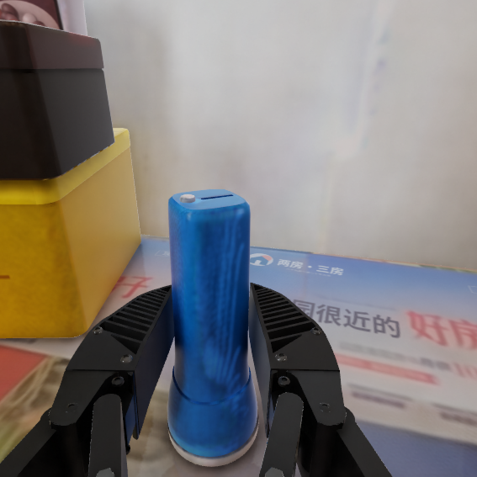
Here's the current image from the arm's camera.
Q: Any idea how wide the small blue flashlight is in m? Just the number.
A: 0.033
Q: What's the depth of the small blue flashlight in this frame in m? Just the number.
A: 0.147
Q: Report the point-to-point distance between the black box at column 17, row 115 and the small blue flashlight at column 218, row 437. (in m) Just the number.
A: 0.184
